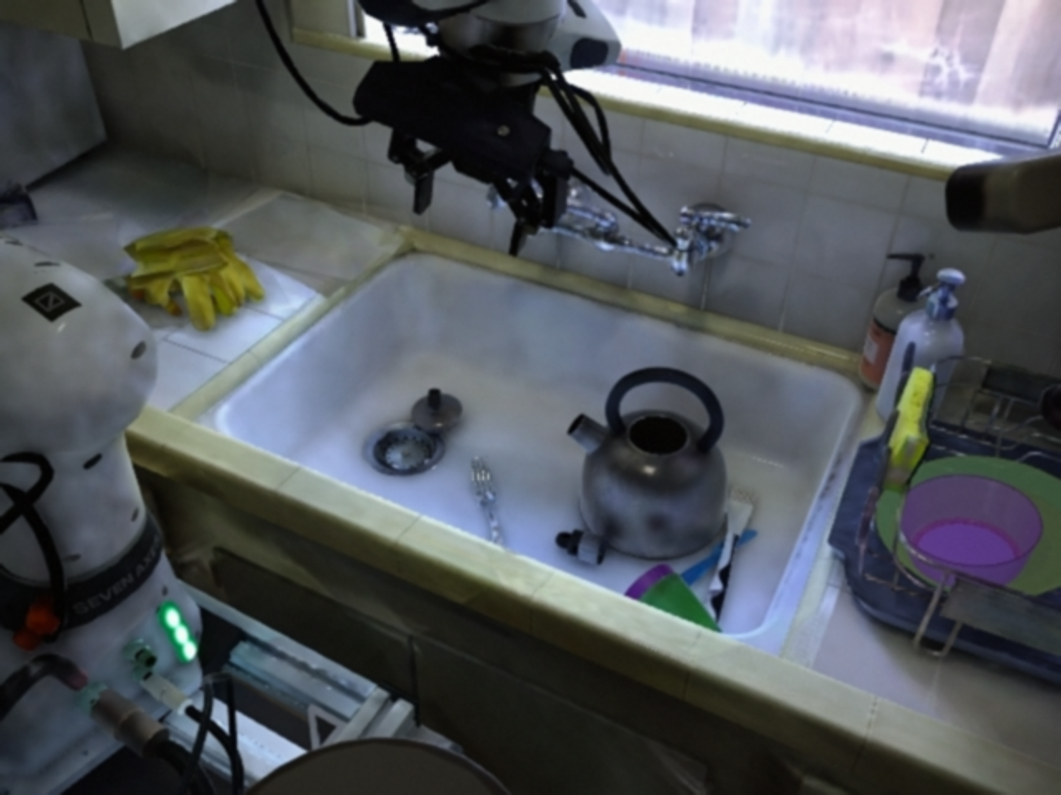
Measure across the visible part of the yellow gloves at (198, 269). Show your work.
Real span ~ 13.6 cm
Opposite edges: (145, 299), (233, 251)
Span in pixels = sqrt((233 - 145)**2 + (299 - 251)**2) = 100 px
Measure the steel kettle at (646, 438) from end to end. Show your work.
Real span ~ 24.6 cm
Opposite edges: (642, 369), (654, 561)
Span in pixels = sqrt((654 - 642)**2 + (561 - 369)**2) = 192 px
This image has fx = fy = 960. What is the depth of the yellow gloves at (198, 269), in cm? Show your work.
Distance from the camera = focal length * real span / span in pixels = 960 * 13.6 / 100 = 130.6 cm
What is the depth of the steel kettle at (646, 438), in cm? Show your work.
Distance from the camera = focal length * real span / span in pixels = 960 * 24.6 / 192 = 123.0 cm
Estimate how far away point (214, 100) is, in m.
1.531
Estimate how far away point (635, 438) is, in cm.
132.6
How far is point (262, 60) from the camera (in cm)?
143.8
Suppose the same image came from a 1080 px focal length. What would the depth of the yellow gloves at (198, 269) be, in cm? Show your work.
Distance from the camera = focal length * real span / span in pixels = 1080 * 13.6 / 100 = 146.9 cm
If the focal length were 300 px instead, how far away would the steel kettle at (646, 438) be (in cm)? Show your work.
Distance from the camera = focal length * real span / span in pixels = 300 * 24.6 / 192 = 38.4 cm
